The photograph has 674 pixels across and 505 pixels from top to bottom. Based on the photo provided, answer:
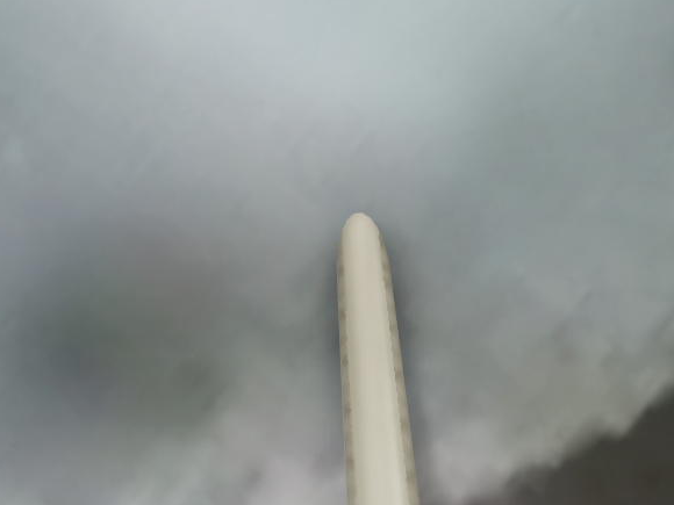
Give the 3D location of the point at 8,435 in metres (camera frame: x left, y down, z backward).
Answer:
(0.076, 0.043, -0.206)

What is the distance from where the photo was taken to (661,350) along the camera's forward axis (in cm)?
19.8

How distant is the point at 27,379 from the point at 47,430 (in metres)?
0.013

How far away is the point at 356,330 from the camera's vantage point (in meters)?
0.191

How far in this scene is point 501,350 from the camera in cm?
20.1

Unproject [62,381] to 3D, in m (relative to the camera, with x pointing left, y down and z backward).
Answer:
(0.064, 0.030, -0.207)

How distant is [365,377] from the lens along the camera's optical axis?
7.27 inches

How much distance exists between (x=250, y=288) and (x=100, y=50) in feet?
0.225

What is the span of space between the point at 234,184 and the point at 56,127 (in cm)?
4.6

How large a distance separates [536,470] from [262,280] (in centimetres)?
7.6

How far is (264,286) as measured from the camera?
0.674 feet

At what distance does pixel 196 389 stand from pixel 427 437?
5.4cm

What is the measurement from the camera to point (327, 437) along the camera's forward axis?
20.1 centimetres

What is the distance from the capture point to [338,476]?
0.200 m

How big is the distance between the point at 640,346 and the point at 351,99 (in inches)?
3.44

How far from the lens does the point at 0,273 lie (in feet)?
0.689

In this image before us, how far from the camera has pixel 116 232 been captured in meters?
0.209

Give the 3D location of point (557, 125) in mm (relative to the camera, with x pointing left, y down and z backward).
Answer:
(-51, -29, -205)
